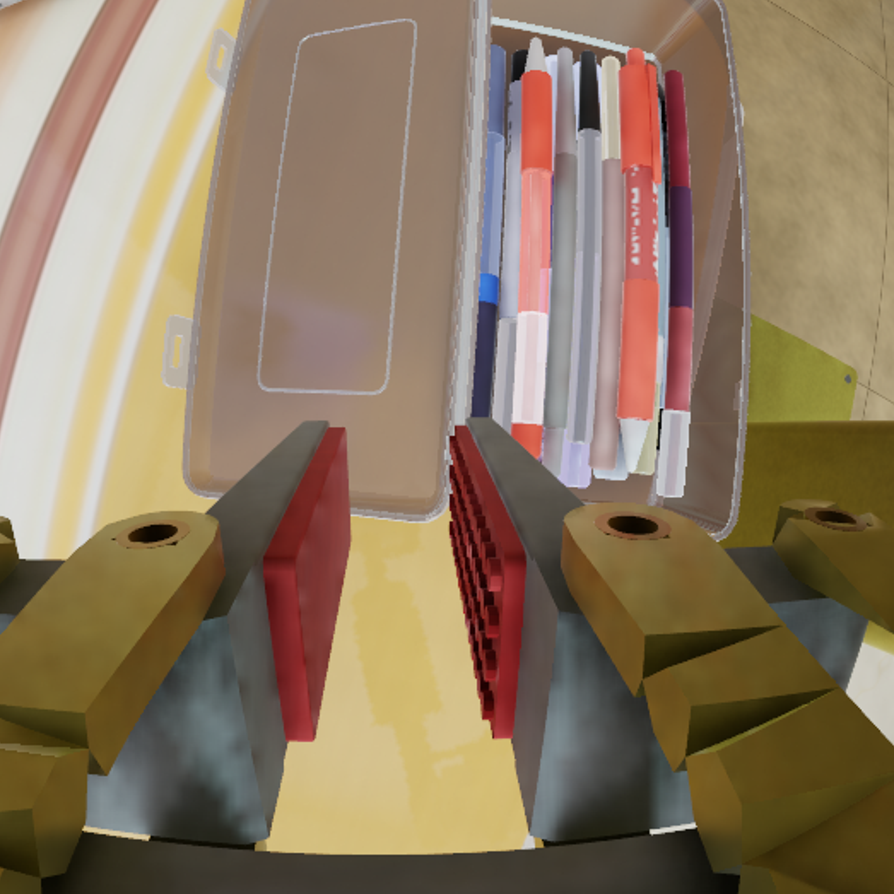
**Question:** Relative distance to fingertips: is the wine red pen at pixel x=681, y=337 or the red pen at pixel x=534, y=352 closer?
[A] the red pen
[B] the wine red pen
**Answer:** [A] the red pen

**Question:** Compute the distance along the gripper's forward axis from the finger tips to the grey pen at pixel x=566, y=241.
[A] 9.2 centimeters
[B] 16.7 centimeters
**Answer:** [A] 9.2 centimeters

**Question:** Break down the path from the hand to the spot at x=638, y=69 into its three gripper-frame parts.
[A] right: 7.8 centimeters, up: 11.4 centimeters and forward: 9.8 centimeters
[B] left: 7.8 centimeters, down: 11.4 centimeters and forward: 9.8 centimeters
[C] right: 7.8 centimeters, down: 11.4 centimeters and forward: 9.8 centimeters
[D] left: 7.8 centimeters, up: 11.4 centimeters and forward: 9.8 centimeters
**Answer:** [A] right: 7.8 centimeters, up: 11.4 centimeters and forward: 9.8 centimeters

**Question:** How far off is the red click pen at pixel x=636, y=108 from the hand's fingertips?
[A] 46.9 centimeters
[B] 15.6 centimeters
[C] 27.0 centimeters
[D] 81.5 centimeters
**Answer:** [B] 15.6 centimeters

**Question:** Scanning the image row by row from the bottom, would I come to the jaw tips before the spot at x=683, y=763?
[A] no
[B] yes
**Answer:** [A] no

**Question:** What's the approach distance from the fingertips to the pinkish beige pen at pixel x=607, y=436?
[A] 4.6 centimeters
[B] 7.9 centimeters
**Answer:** [B] 7.9 centimeters

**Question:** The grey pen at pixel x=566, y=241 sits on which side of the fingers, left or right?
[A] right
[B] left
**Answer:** [A] right

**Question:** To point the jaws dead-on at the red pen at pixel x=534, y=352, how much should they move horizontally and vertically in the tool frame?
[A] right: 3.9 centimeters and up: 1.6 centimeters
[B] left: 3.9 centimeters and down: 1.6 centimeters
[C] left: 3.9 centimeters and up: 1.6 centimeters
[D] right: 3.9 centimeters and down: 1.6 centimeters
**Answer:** [A] right: 3.9 centimeters and up: 1.6 centimeters

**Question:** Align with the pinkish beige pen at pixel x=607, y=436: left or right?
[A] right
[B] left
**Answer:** [A] right

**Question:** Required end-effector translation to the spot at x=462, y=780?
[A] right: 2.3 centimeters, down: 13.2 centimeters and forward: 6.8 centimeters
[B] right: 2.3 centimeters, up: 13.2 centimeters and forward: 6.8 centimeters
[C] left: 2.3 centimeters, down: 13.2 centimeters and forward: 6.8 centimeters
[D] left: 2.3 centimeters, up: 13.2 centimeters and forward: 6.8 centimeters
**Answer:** [A] right: 2.3 centimeters, down: 13.2 centimeters and forward: 6.8 centimeters

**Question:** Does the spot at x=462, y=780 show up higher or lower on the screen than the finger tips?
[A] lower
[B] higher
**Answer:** [A] lower

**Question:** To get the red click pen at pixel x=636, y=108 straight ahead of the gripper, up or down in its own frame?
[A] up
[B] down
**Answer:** [A] up

